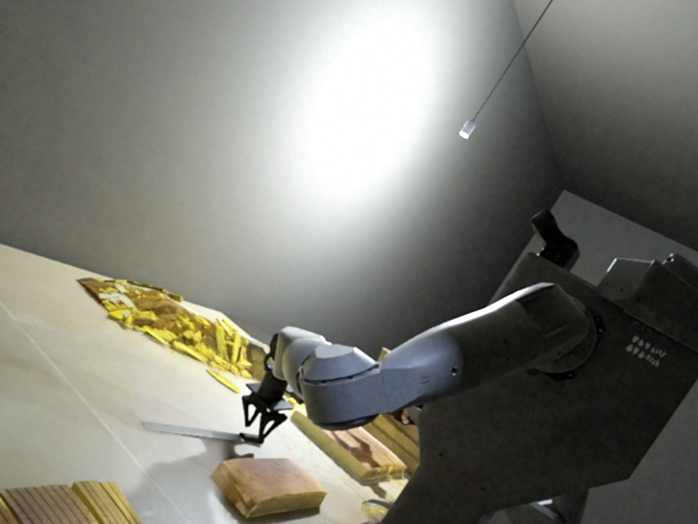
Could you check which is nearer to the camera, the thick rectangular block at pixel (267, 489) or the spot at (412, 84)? The thick rectangular block at pixel (267, 489).
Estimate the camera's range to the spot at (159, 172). 183cm.
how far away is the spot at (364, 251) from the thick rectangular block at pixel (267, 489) 204cm.
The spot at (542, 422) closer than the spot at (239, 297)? Yes.
